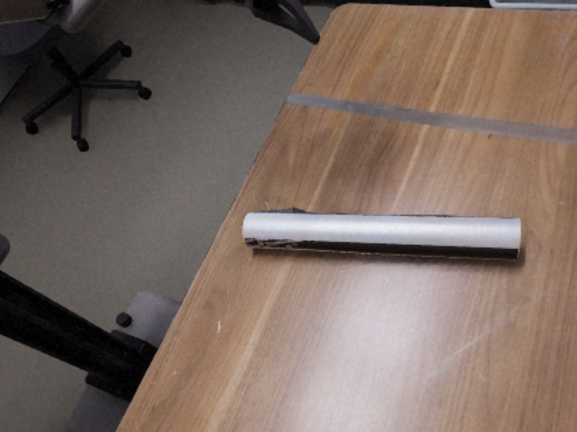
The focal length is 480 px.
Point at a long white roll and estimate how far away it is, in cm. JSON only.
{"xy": [390, 234], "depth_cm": 54.0}
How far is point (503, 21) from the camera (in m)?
0.70
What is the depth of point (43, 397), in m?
1.63
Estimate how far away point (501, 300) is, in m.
0.52
